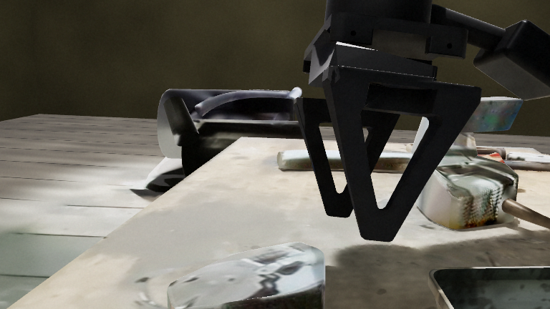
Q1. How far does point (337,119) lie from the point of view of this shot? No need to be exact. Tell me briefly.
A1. About 0.23 metres.

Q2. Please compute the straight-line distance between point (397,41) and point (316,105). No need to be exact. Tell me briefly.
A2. Around 0.09 metres, point to point.

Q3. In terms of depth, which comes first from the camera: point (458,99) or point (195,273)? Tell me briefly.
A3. Should be point (458,99).

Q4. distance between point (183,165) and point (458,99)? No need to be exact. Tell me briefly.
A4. Best guess: 1.16 metres.

